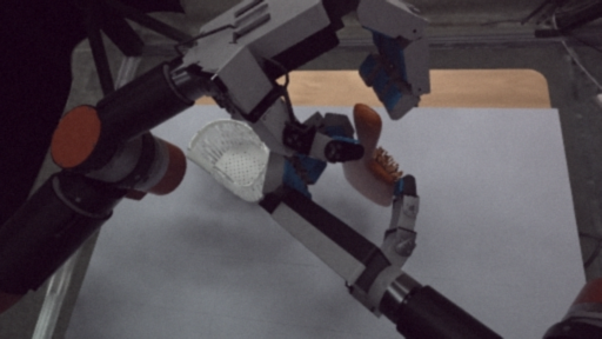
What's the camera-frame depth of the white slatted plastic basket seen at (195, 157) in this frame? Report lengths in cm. Roughly 52.9 cm
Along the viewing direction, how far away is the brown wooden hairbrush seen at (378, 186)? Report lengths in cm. Roughly 44.3 cm
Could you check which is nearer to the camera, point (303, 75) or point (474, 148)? Point (474, 148)
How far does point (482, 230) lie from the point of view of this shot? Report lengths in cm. Roughly 55.8 cm
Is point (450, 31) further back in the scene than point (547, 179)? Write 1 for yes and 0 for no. 1
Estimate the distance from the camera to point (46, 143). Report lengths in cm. Roughly 152.5 cm
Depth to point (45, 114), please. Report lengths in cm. Roughly 151.4 cm
